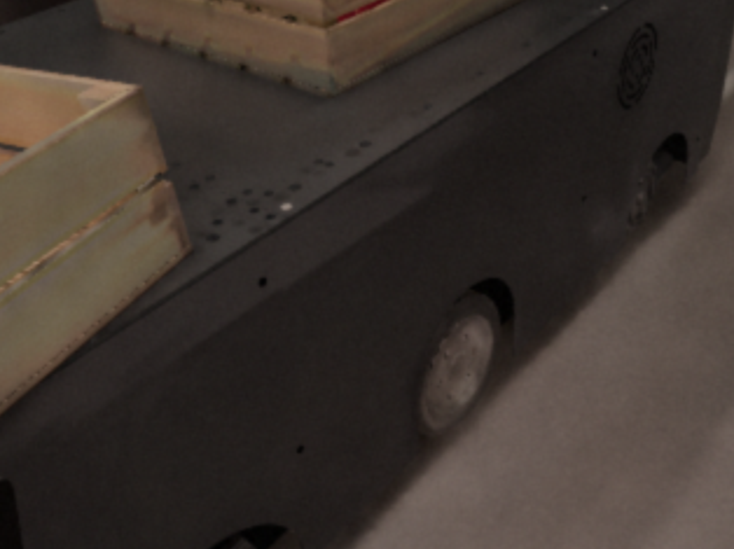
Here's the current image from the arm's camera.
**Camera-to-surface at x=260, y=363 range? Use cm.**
Around 74.3 cm.

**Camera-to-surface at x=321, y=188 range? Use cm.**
Around 74.9 cm.

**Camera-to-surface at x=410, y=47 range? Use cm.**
Around 97.0 cm.

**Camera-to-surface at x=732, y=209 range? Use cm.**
Around 151.3 cm.

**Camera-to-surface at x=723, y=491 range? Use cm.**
Around 99.1 cm.

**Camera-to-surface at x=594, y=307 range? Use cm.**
Around 131.7 cm.

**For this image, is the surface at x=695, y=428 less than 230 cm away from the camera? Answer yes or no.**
yes

